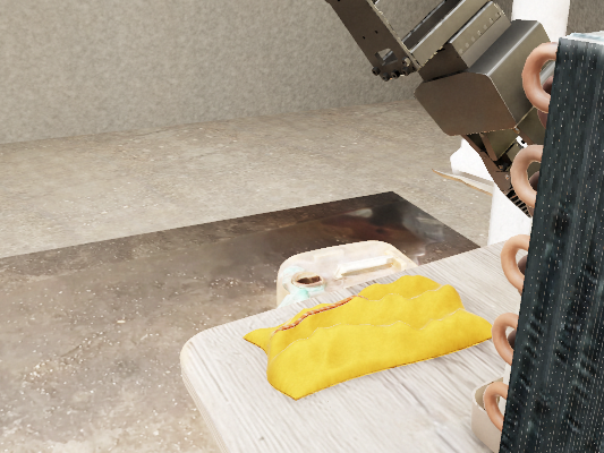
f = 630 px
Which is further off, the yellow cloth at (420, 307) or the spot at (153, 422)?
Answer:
the spot at (153, 422)
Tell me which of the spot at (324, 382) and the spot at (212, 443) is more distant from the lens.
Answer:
the spot at (212, 443)
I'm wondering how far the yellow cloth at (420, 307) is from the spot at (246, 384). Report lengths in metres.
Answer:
about 0.138 metres
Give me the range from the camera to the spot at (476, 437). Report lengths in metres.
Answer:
about 0.371 metres
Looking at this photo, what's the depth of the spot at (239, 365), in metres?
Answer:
about 0.438 metres
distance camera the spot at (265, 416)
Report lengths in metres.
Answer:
about 0.392 metres
